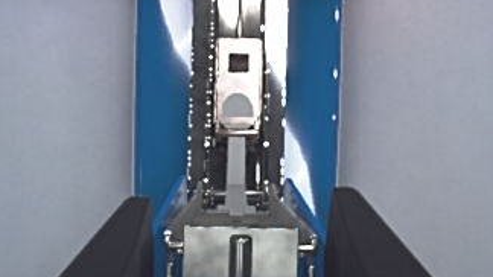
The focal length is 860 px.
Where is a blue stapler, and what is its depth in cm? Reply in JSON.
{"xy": [221, 9], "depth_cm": 21.8}
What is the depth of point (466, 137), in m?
0.233
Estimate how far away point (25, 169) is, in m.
0.228
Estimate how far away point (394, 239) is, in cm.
9.2
